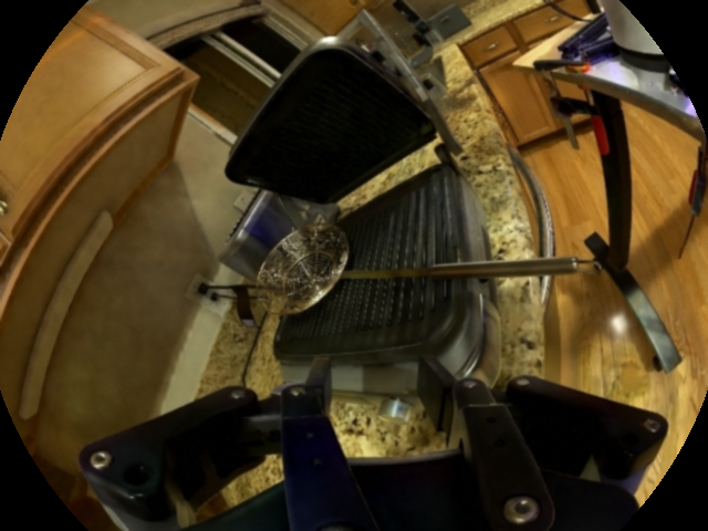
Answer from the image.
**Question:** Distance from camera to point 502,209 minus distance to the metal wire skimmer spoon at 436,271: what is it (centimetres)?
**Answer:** 9.5

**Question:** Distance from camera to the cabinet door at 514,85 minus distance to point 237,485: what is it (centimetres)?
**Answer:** 67.8

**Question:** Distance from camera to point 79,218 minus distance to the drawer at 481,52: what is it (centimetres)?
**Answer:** -66.9

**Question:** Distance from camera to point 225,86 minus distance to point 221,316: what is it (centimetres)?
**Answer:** 20.8

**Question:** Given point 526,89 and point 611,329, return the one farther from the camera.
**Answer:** point 526,89

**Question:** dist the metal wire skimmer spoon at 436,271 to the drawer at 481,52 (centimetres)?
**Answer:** 151.1

